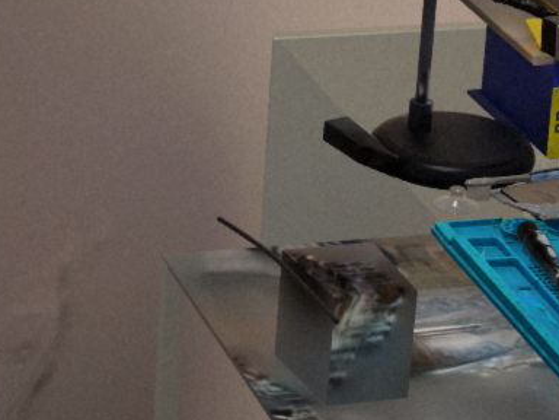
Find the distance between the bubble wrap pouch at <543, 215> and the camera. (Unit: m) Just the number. 2.86
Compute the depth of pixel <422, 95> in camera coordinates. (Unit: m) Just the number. 2.99
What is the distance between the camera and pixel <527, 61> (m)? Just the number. 3.04
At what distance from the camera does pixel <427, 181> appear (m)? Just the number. 2.94
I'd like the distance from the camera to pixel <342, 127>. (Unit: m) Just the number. 3.01
